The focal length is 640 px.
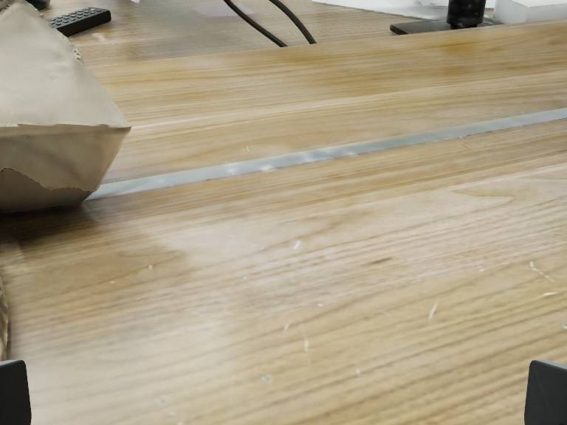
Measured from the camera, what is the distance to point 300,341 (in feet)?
0.97

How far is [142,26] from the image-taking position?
3.004ft

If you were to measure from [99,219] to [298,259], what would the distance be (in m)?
0.13

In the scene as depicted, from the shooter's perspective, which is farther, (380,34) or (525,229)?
(380,34)

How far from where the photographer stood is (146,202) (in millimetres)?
408

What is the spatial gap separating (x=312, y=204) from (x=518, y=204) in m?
0.13

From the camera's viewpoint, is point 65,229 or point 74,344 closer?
point 74,344

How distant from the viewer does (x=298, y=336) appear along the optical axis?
0.986ft

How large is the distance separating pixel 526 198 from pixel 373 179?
0.10 m

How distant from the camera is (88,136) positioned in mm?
346

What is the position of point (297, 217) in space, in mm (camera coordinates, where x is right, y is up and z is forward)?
(8, -3, 393)

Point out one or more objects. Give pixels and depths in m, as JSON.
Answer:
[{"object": "black remote control", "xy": [87, 19], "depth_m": 0.894}]

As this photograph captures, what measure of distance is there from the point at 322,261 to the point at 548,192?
0.571 ft

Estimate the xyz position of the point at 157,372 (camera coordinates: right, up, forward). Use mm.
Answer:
(-55, -71, 280)

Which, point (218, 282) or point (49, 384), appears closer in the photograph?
point (49, 384)

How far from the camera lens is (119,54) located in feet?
2.63

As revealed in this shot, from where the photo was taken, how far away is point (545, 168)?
452 millimetres

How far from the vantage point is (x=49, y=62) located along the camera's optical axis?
33.7cm
